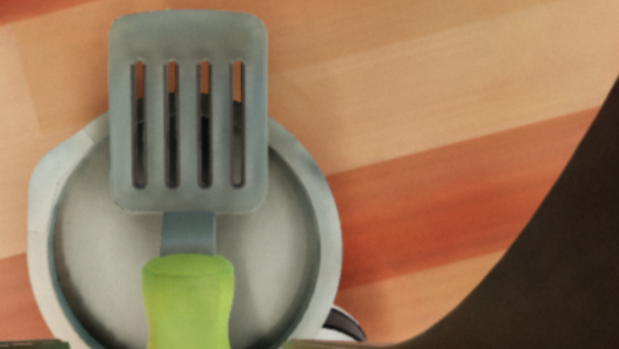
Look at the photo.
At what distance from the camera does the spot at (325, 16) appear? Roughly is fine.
Approximately 18 cm.
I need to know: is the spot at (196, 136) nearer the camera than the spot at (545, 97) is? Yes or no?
Yes.
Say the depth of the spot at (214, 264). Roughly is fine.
Approximately 13 cm.
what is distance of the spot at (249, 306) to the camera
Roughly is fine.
Approximately 16 cm.
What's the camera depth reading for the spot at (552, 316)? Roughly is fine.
Approximately 3 cm.
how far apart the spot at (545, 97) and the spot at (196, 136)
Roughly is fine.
Approximately 10 cm.
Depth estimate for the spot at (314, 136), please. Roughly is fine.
Approximately 18 cm.
